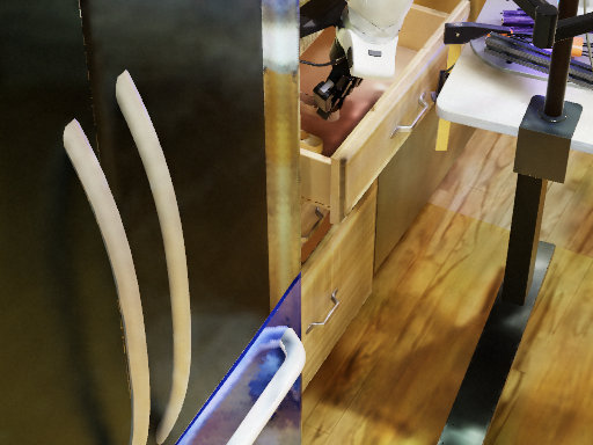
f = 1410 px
Is the spot at pixel column 279, row 6 further back in the scene than the spot at pixel column 478, row 374?
a: Yes
b: No
Answer: b
Guess how far the spot at pixel column 216, row 143 is from the lens.
a: 0.8 m
b: 0.6 m
c: 1.7 m
d: 1.2 m
Answer: c
In this image, which is closer: the spot at pixel column 320, row 297 or the spot at pixel column 261, row 141?
a: the spot at pixel column 320, row 297
b: the spot at pixel column 261, row 141
Answer: b
